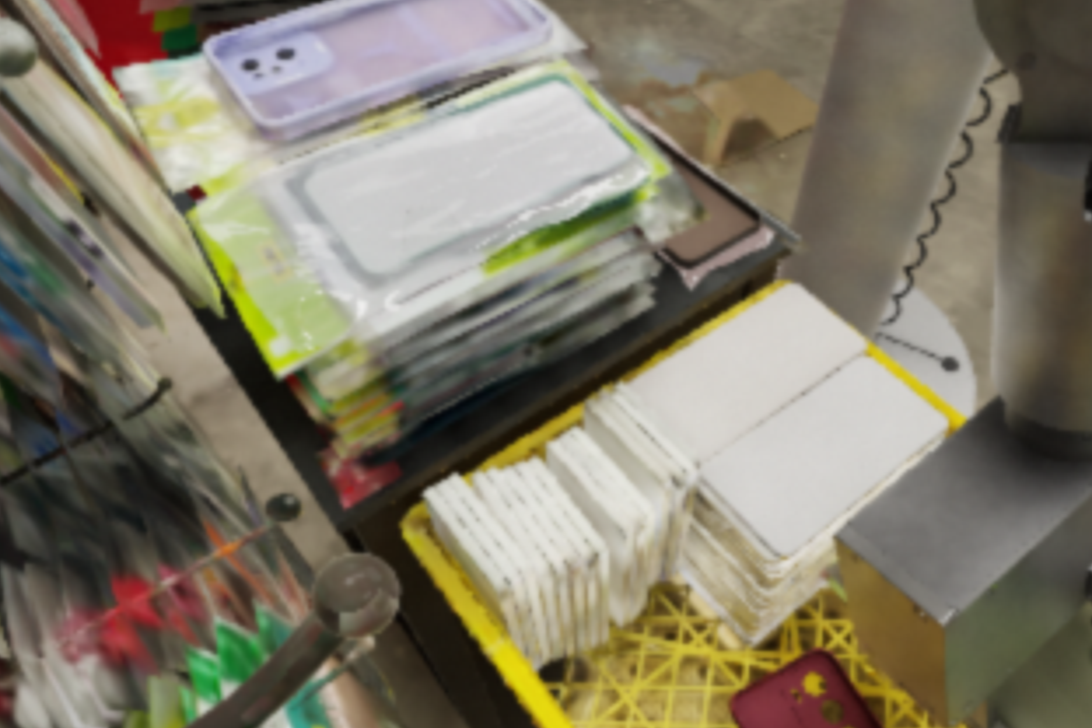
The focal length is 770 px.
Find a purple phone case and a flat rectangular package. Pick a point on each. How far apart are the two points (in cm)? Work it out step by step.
Purple phone case: pixel (390, 61), depth: about 42.1 cm
Flat rectangular package: pixel (554, 162), depth: about 39.9 cm
Offset in the image plane: about 11.0 cm
Depth offset = 42.1 - 39.9 = 2.2 cm
Distance = sqrt(offset in the image plane^2 + depth offset^2) = sqrt(11.0^2 + 2.2^2) = 11.2 cm
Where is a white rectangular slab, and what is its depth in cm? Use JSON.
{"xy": [789, 362], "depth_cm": 50.9}
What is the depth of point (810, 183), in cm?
92.5
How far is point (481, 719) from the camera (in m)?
0.810
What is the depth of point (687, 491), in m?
0.442
